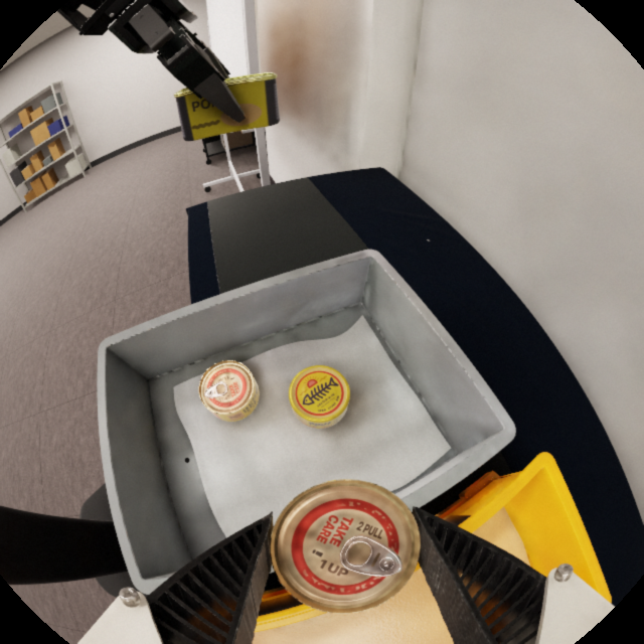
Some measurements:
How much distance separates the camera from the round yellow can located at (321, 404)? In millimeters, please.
Looking through the camera, the round yellow can located at (321, 404) is about 320 mm away.
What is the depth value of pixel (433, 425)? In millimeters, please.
The photo places pixel (433, 425) at a depth of 333 mm.
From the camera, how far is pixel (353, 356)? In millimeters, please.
In this image, the depth of pixel (353, 356) is roughly 395 mm.
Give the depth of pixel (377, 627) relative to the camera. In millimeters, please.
The depth of pixel (377, 627) is 181 mm.
